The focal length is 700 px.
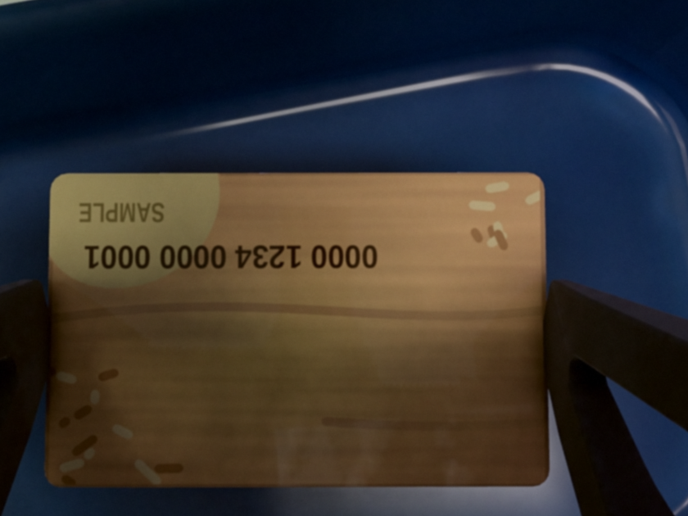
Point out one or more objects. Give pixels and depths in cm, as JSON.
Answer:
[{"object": "wood-patterned credit card", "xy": [237, 359], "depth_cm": 12.1}]

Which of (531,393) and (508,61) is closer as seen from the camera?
(531,393)

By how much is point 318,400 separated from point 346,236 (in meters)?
0.03

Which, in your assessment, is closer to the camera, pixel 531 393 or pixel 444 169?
pixel 531 393

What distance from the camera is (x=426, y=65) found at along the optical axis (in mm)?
201

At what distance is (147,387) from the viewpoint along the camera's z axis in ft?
0.40

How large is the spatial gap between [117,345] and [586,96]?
15.2 cm

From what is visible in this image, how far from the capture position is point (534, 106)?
0.20 m

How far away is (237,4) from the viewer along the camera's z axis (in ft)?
0.50

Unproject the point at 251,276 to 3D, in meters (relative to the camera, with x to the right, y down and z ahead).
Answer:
(-0.016, 0.003, 0.122)

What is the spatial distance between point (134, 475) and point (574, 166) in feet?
0.48

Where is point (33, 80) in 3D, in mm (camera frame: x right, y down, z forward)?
(-76, -43, 170)

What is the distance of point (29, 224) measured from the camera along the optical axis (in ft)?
0.66

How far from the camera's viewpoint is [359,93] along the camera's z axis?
204mm

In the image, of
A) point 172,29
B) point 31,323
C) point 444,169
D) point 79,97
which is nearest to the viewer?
point 31,323

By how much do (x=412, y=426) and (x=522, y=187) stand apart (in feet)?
0.15

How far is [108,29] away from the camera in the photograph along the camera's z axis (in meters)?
0.15

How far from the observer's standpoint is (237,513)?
19.9 cm
